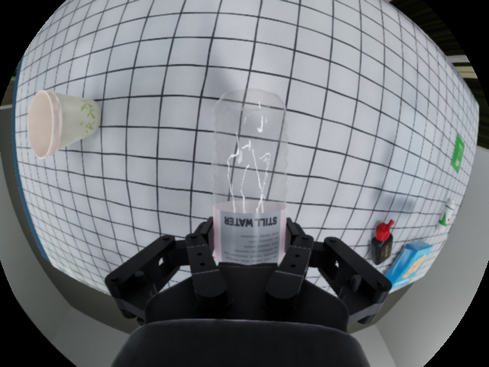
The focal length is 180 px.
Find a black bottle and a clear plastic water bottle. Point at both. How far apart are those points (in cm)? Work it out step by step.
Black bottle: pixel (377, 247), depth ≈ 24.0 cm
Clear plastic water bottle: pixel (257, 158), depth ≈ 11.0 cm
Offset across the image ≈ 26.6 cm
Depth offset = 24.0 − 11.0 = 13.0 cm
Distance = √(offset across the image² + depth offset²) = √(26.6² + 13.0²) = 29.6 cm
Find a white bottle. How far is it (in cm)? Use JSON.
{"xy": [438, 227], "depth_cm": 27.0}
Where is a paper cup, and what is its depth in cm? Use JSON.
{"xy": [59, 110], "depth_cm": 9.2}
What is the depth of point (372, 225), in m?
0.253
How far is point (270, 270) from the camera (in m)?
0.078
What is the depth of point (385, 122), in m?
0.190
